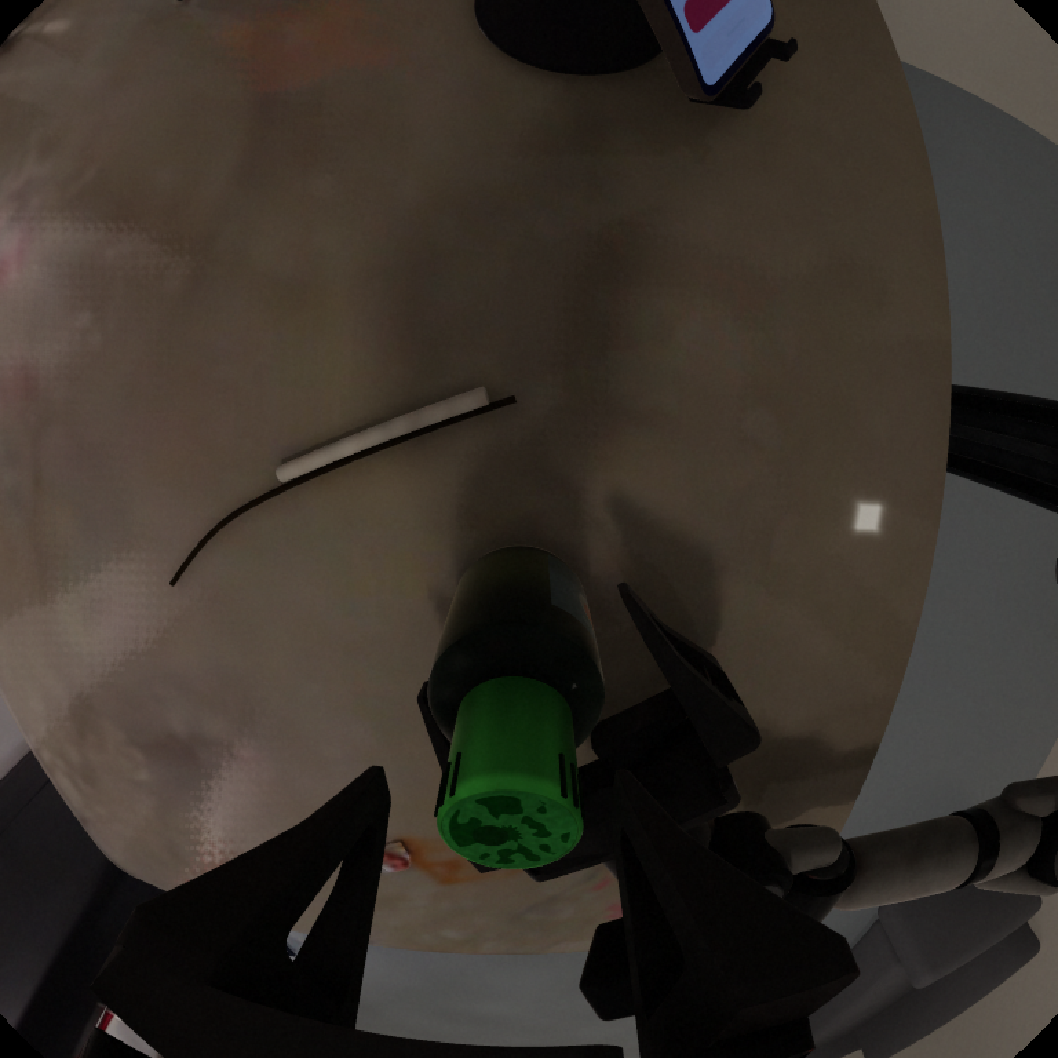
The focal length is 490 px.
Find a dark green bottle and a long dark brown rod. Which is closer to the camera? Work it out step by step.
Dark green bottle: pixel (499, 599), depth ~ 16.7 cm
Long dark brown rod: pixel (294, 484), depth ~ 21.2 cm
Compare the depths: 16.7 < 21.2
Answer: dark green bottle
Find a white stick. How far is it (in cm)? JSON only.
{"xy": [332, 455], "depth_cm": 20.4}
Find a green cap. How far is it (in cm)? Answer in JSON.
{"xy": [482, 790], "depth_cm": 10.1}
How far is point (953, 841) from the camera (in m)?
0.201
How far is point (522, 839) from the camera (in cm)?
10.7
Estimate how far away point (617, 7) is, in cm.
13.6
